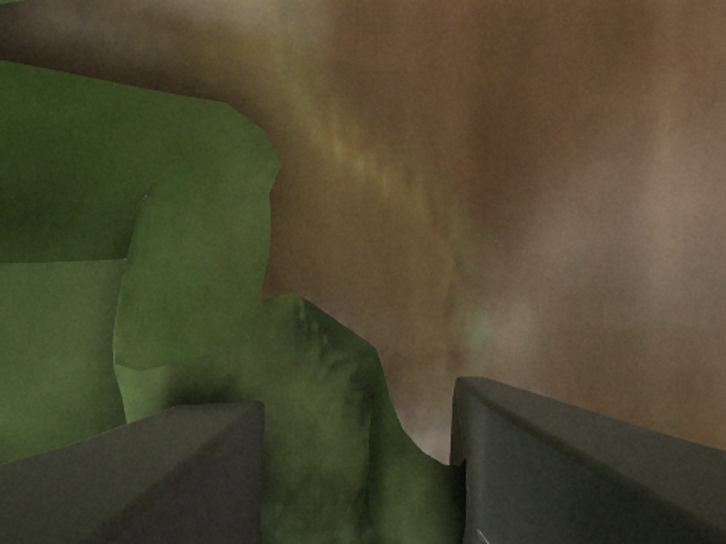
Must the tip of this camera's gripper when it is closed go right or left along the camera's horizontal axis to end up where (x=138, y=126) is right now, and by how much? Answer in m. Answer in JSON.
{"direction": "left", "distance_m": 0.019}

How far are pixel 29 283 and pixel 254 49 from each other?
0.03m

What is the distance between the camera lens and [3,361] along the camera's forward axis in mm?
62

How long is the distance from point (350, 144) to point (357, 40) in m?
0.01

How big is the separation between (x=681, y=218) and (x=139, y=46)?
58mm

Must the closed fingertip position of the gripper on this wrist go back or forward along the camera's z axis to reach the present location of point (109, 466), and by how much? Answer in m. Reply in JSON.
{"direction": "back", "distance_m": 0.040}

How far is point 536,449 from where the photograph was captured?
42 millimetres

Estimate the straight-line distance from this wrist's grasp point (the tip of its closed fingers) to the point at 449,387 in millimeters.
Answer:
28

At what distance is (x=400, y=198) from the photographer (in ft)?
0.29

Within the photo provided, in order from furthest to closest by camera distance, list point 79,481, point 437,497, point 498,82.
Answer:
point 498,82 → point 437,497 → point 79,481

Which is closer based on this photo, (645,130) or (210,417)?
(210,417)

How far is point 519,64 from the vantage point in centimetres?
7.9

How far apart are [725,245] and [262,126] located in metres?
0.05

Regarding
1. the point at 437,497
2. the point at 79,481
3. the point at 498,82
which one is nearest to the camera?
the point at 79,481

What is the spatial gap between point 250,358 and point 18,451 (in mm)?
24

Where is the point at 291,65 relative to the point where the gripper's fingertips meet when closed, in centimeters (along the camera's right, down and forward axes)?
(-0.8, -3.6, 0.9)

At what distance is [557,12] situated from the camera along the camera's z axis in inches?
3.01

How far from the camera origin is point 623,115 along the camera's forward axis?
0.08 metres

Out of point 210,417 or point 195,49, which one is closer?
point 210,417

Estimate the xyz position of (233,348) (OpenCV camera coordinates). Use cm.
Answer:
(-0.8, 0.5, 5.3)

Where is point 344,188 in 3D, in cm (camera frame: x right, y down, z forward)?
(-0.2, -0.9, 8.8)

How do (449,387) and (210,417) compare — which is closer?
(210,417)

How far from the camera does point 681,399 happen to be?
0.313 feet

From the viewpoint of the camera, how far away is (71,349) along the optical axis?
0.06 meters

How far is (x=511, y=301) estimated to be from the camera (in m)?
0.09

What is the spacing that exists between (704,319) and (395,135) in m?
0.04

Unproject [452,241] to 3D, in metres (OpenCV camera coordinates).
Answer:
(0.010, -0.003, 0.089)
